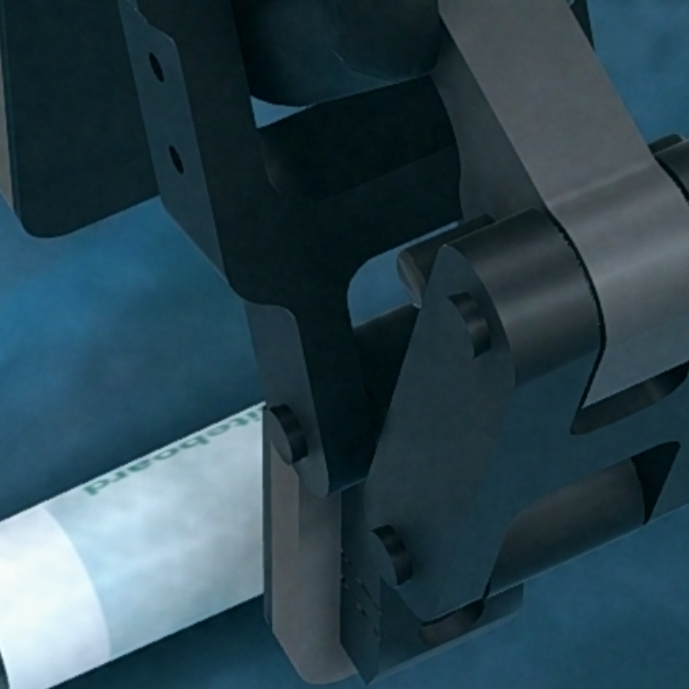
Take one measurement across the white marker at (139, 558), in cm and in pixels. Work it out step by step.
Actual size ≈ 1.5 cm
Opposite edges: (102, 475), (173, 632)
Apparent size = √((173 - 102)² + (632 - 475)²) = 172 px
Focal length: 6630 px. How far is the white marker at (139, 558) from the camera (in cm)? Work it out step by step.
Depth = focal length · actual size / apparent size = 6630 · 1.5 / 172 = 57.8 cm
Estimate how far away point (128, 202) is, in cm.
60.7
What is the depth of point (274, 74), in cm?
51.0
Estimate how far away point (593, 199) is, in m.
0.480
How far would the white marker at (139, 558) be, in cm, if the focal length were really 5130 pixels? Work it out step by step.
Depth = focal length · actual size / apparent size = 5130 · 1.5 / 172 = 44.7 cm
